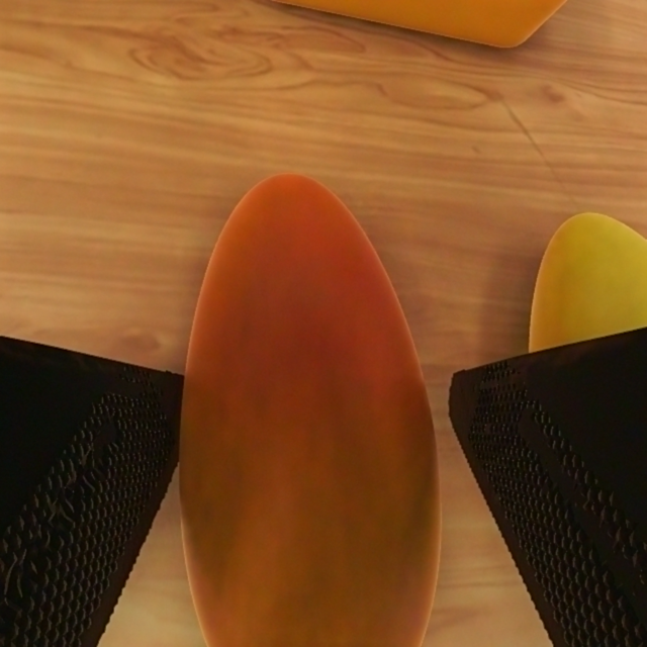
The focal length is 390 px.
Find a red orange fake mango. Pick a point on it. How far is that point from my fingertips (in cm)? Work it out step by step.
Where the fingertips would meet: at (318, 367), depth ≈ 9.3 cm
Red orange fake mango: at (304, 544), depth ≈ 6.0 cm
Ahead = object depth - fingertip depth = 6.0 - 9.3 = -3.3 cm
Right of the fingertips ≈ -0.2 cm
Down from the fingertips ≈ 2.4 cm
Total distance = √(ahead² + right² + down²) = √((-3.3)² + (-0.2)² + 2.4²) = 4.1 cm
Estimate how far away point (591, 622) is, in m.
0.050
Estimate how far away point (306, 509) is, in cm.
6.1
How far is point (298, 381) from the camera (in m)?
0.067
